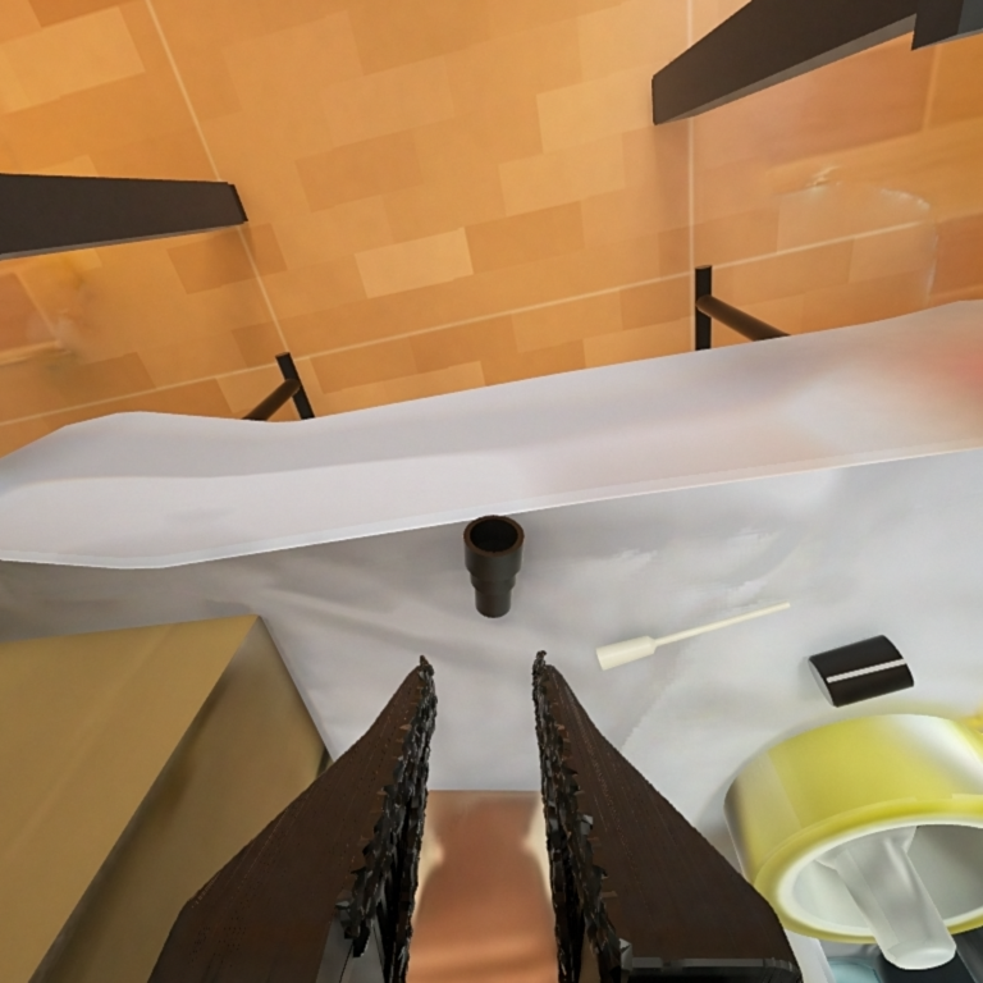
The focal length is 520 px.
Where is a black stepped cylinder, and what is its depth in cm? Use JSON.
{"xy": [502, 562], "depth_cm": 14.6}
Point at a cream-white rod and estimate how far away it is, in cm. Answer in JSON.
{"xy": [623, 648], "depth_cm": 18.2}
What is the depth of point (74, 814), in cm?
12.0
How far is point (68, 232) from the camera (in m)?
0.35
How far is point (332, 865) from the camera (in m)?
0.07
